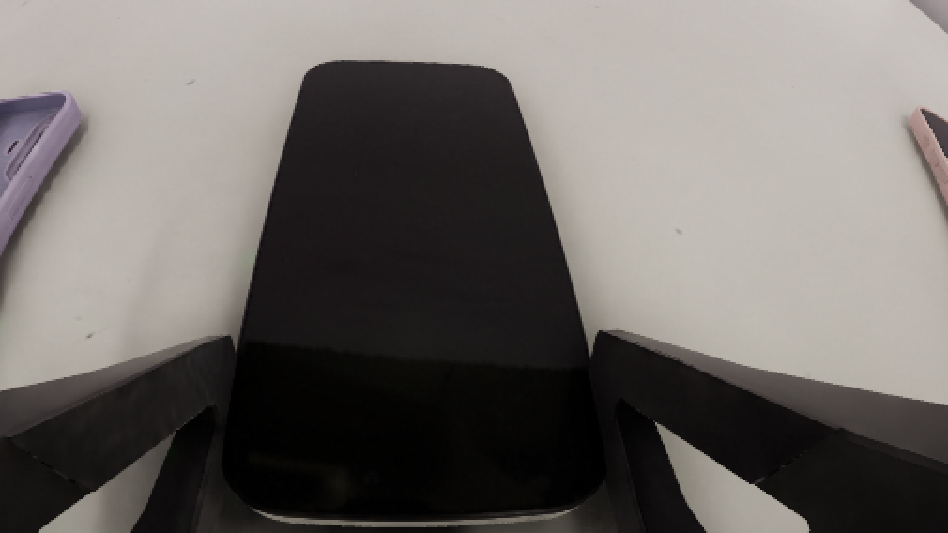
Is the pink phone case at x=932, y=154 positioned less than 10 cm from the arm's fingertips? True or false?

False

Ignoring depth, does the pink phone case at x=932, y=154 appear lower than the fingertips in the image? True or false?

False

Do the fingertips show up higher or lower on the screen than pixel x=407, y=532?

Higher

